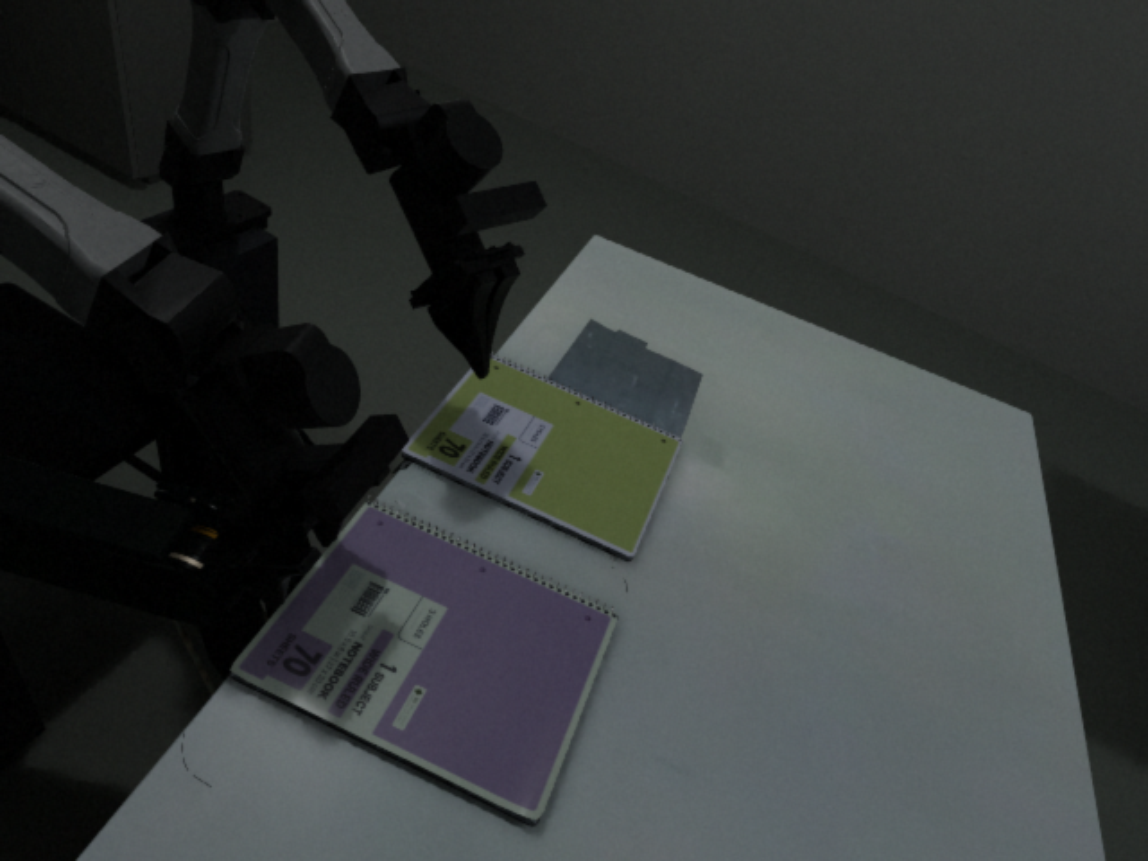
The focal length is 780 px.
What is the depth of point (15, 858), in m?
1.09
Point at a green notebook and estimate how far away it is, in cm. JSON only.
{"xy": [556, 463], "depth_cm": 84.1}
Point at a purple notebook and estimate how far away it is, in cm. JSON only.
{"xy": [447, 639], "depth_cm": 65.9}
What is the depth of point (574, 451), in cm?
86.2
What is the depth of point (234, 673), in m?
0.59
